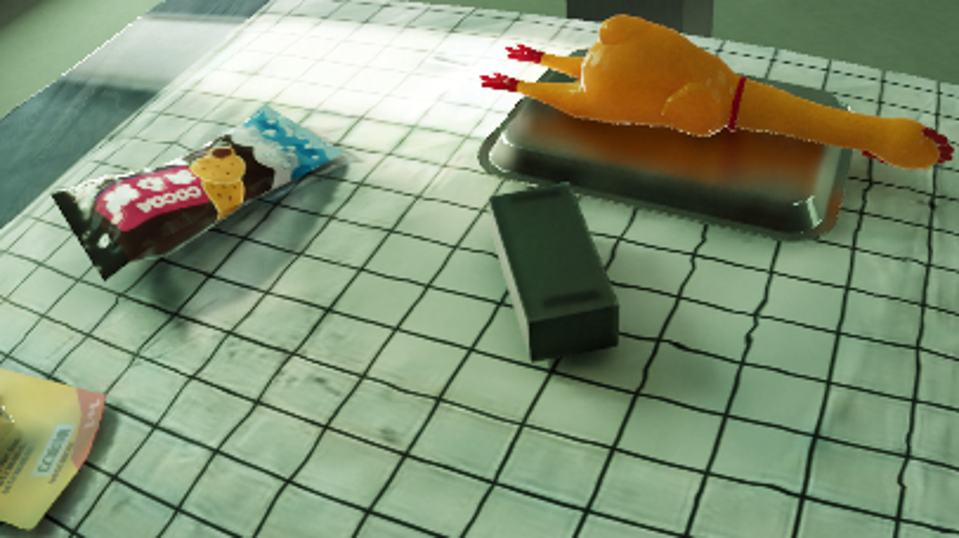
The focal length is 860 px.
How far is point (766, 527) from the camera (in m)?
0.38
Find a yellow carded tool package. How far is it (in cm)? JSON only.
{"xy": [12, 418], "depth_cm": 42.1}
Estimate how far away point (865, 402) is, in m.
0.43
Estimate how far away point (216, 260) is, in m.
0.53
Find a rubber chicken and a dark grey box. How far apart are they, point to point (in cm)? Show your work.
Rubber chicken: pixel (709, 100), depth ≈ 55.9 cm
Dark grey box: pixel (542, 246), depth ≈ 47.4 cm
Gap across the image ≈ 14.5 cm
Depth gap = 55.9 - 47.4 = 8.5 cm
Total distance = sqrt(gap across the image^2 + depth gap^2) = sqrt(14.5^2 + 8.5^2) = 16.8 cm
